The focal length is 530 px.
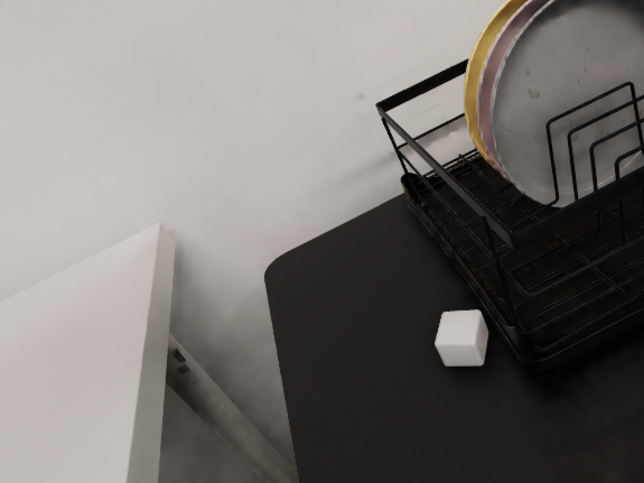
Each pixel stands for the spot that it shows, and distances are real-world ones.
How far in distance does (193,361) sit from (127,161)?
0.241m

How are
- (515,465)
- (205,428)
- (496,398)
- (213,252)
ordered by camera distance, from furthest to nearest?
(205,428) > (213,252) > (496,398) > (515,465)

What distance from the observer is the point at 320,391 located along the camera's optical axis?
44.0cm

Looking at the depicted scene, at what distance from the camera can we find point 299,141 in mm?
636

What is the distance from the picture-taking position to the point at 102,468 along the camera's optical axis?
1.157ft

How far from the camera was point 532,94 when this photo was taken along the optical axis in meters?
0.408

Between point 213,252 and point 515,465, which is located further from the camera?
point 213,252

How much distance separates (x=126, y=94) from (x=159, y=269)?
18.5 centimetres

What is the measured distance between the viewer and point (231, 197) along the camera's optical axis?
2.149 ft

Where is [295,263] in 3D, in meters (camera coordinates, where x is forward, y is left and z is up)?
(0.609, 0.027, -0.025)

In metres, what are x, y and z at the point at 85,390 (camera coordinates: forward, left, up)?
(0.430, 0.173, -0.111)

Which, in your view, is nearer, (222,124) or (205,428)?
(222,124)

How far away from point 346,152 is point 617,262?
0.357 metres

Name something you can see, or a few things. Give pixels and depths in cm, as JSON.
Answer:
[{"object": "white cube", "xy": [454, 330], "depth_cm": 38.5}]

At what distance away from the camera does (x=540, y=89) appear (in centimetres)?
40.7

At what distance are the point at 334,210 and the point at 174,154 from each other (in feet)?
0.653

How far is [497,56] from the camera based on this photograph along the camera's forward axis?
0.420 metres

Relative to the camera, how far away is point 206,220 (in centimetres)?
66.4
